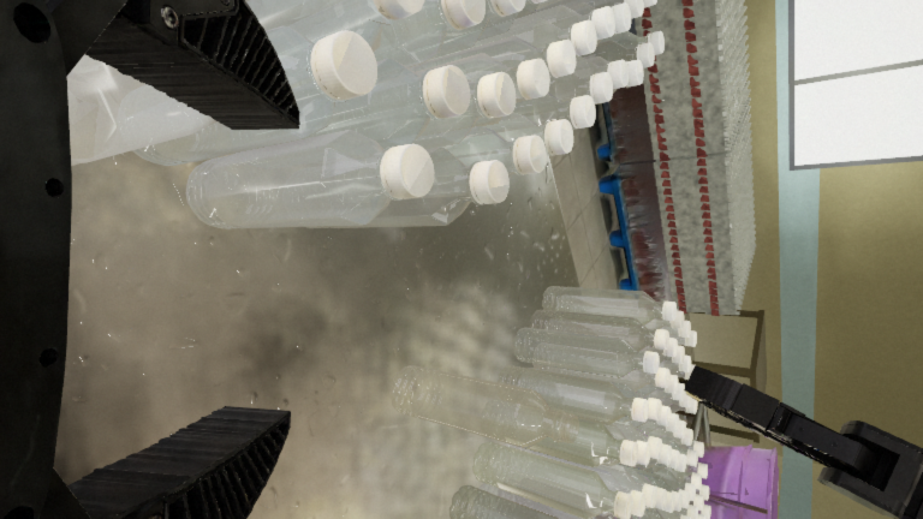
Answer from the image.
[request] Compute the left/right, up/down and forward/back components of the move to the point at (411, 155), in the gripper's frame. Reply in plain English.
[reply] The gripper should go 3.3 cm to the right, 6.1 cm up and 7.2 cm forward.
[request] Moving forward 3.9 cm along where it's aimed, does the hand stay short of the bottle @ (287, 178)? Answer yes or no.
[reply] yes
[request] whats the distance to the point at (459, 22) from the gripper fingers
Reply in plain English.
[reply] Something like 20.3 cm.
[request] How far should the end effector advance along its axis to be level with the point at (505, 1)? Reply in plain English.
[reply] About 15.9 cm.
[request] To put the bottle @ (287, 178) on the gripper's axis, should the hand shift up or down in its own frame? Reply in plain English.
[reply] You'd move up.
